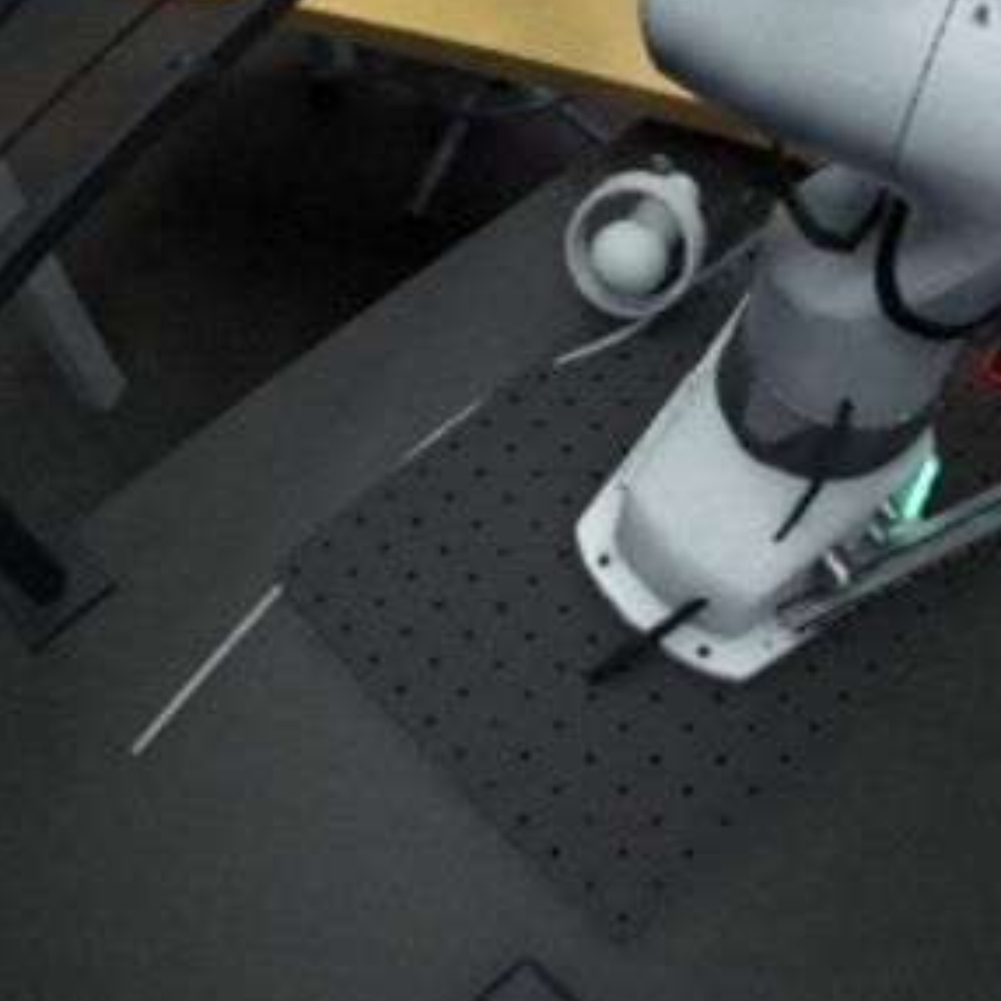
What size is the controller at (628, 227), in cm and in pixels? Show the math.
True span ≈ 8.9 cm
Edge pixels: (593, 192), (687, 286)
Span in the image = √((687 − 593)² + (286 − 192)²) = 133 px
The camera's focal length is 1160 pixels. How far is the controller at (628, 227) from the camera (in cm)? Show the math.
Depth = focal length × true span / span in the image = 1160 × 8.9 / 133 = 77.6 cm
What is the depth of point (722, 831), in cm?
58.9
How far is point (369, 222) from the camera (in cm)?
204.9
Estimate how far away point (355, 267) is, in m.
1.991
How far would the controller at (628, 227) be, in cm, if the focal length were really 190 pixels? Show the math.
Depth = focal length × true span / span in the image = 190 × 8.9 / 133 = 12.7 cm
